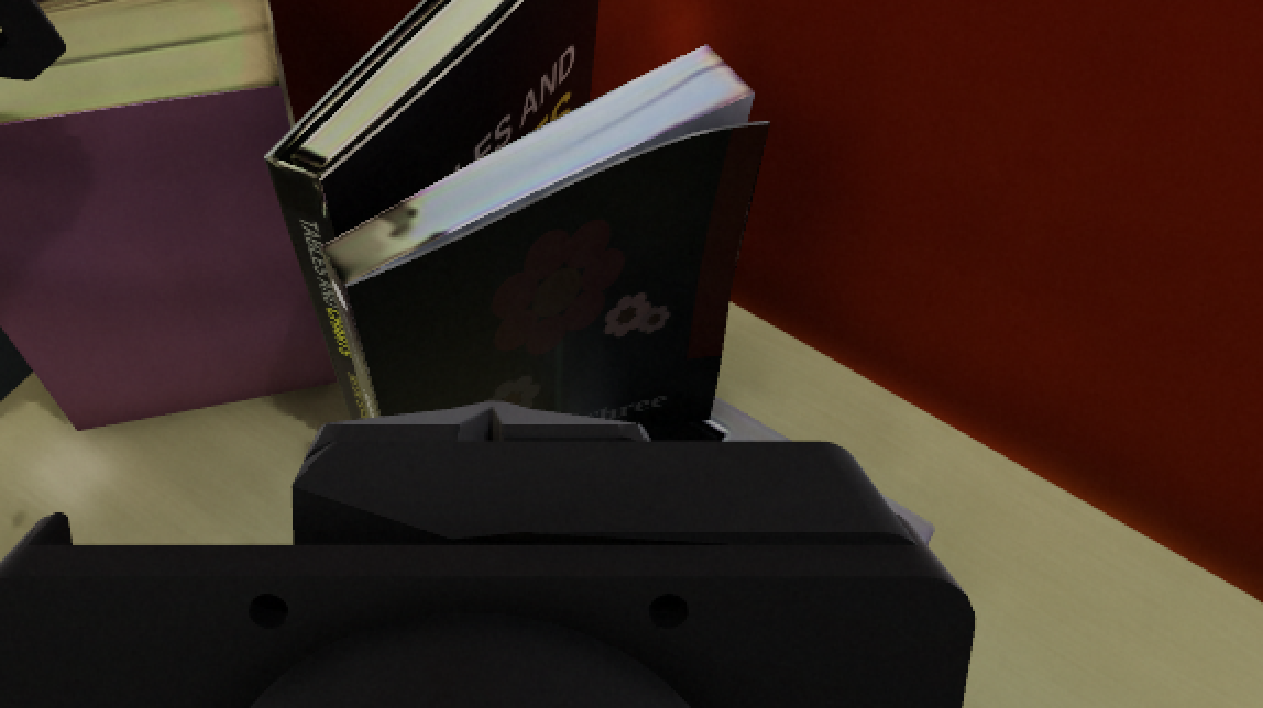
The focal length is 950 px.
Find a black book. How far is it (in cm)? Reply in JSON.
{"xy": [504, 302], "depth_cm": 31.1}
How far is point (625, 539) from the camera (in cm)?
10.1
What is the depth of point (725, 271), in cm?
35.9
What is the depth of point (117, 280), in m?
0.36
